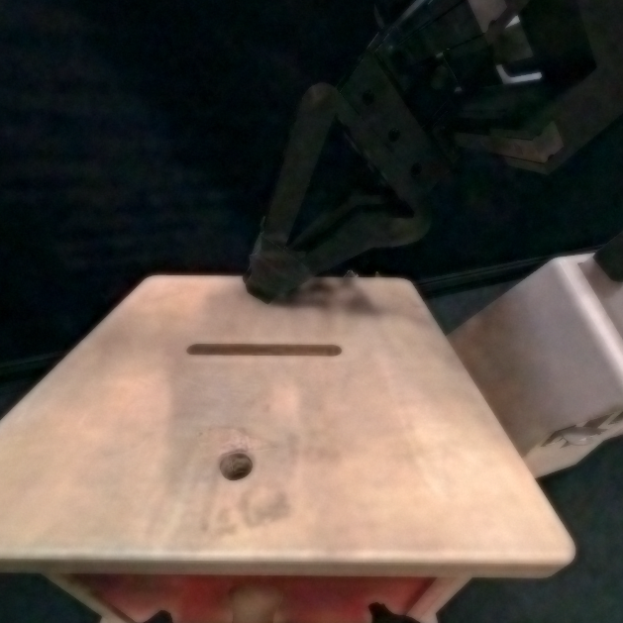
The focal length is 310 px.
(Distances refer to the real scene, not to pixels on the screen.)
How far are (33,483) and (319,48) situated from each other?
0.323m

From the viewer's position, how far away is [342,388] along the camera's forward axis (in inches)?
3.87

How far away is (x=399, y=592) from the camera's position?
0.083 m

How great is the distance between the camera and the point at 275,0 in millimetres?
266

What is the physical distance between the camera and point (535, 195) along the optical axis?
460 millimetres

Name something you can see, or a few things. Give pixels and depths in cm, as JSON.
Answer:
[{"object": "wooden toy coin box", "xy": [317, 413], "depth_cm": 8.8}]

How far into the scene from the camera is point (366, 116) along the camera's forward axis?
4.16 inches

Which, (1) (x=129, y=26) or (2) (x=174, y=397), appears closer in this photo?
(2) (x=174, y=397)

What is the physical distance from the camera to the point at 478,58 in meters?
0.105

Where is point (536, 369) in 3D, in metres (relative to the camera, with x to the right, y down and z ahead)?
(0.104, 0.033, 0.141)

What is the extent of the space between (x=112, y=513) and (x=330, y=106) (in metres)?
0.120

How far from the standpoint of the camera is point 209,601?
0.087 meters

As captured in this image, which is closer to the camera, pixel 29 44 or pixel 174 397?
pixel 174 397

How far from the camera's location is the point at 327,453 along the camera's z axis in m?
0.075

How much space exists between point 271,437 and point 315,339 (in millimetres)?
53

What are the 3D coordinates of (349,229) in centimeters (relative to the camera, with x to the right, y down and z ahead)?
(1.3, -2.3, 12.1)

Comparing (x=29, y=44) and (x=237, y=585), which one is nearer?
(x=237, y=585)

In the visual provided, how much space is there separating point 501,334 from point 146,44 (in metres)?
0.277
